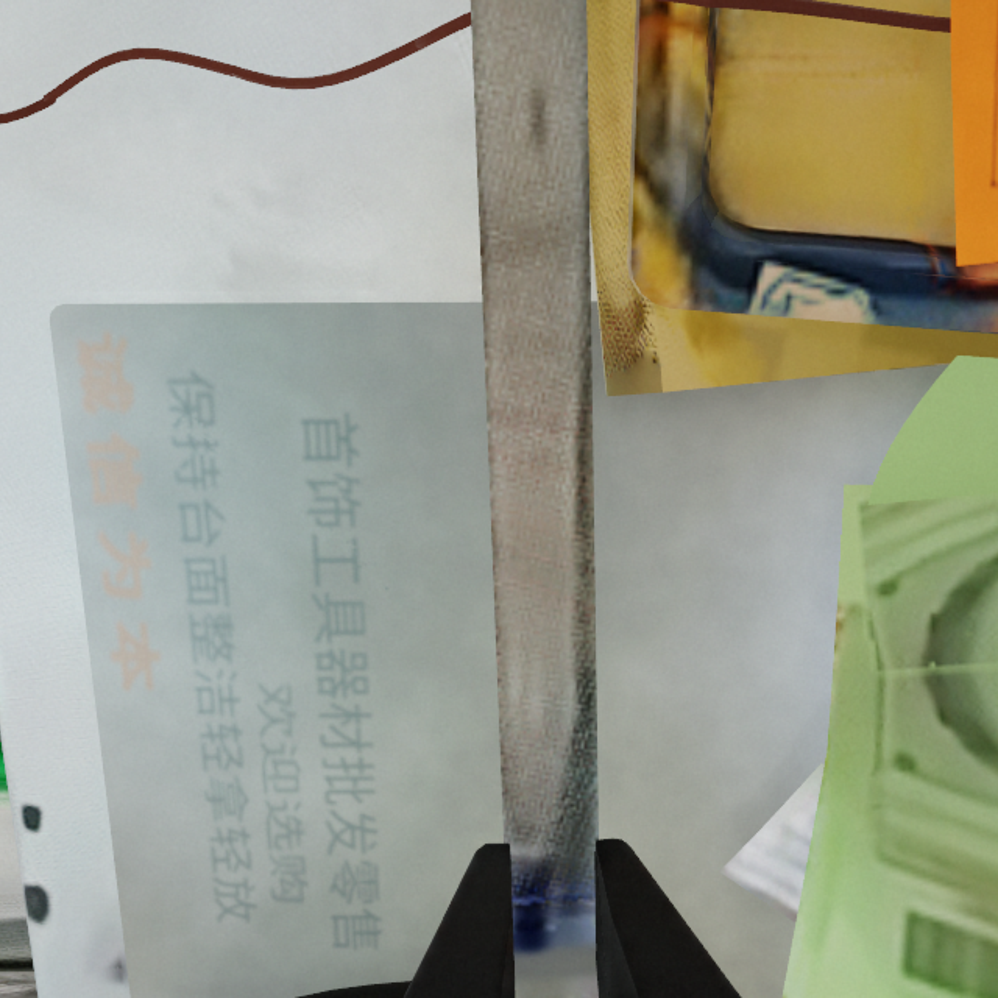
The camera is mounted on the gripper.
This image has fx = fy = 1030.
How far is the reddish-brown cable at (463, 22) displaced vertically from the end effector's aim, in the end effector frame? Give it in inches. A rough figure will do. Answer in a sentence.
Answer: In the wrist camera image, the vertical offset of the reddish-brown cable at (463, 22) from the gripper's pointing line is 3 inches up.
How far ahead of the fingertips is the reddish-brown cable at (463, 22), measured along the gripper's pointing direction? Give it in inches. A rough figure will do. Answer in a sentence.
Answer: The remaining forward travel before the fingers are even with the reddish-brown cable at (463, 22) is 2 inches.
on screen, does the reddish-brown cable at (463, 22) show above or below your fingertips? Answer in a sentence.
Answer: The reddish-brown cable at (463, 22) appears above the fingertips in the photo.
